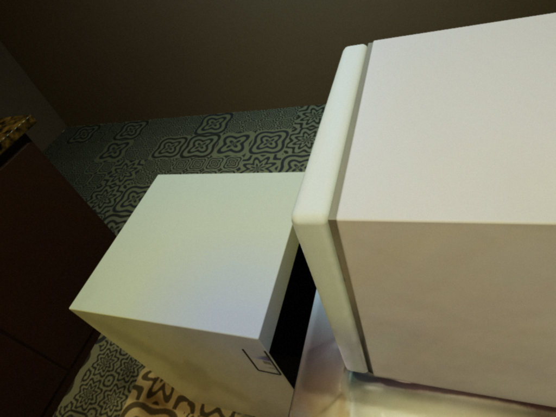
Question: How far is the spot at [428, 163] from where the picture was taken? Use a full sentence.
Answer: The spot at [428, 163] sits 16.7in from the camera.

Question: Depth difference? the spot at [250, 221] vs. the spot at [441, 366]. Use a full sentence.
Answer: The additional distance from the camera to the spot at [250, 221], beyond the spot at [441, 366], is 19.2in.

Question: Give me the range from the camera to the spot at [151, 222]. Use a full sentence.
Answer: From where the picture was taken, the spot at [151, 222] is about 47.9in away.

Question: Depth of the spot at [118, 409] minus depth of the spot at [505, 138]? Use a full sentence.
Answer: The additional distance from the camera to the spot at [118, 409], beyond the spot at [505, 138], is 49.3in.

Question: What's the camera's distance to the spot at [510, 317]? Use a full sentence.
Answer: The spot at [510, 317] sits 18.0in from the camera.

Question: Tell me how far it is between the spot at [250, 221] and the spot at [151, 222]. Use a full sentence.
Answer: Measured point to point, the spot at [250, 221] and the spot at [151, 222] are 13.8in apart.

